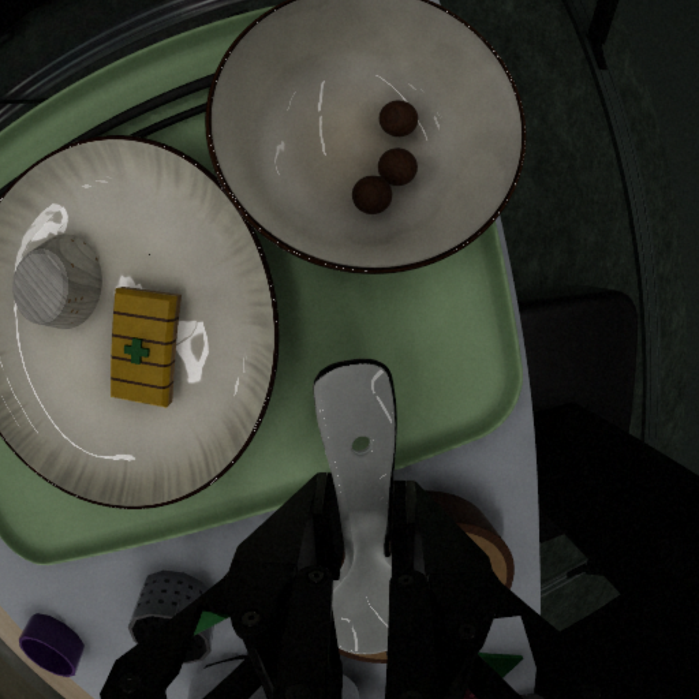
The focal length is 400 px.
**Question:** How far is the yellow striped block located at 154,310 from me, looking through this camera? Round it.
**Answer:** ~17 cm.

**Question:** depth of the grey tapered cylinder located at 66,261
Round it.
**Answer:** ~15 cm.

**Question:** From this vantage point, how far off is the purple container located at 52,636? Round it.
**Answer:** ~21 cm.

